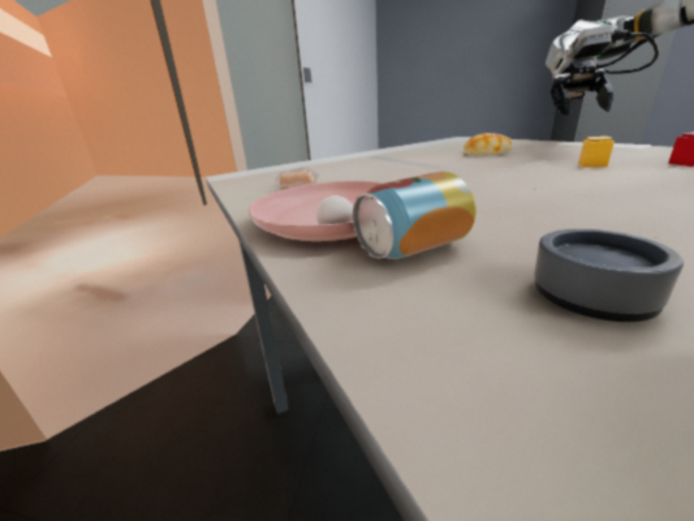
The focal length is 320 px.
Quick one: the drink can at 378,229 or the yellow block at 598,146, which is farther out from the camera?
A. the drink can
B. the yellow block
B

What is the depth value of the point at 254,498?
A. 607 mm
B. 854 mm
B

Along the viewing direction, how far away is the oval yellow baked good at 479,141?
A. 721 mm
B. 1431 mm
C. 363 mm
A

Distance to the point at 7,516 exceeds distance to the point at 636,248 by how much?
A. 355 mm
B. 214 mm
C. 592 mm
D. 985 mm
C

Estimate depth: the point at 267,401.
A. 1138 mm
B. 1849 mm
A

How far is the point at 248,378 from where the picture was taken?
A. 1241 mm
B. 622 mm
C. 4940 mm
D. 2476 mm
A

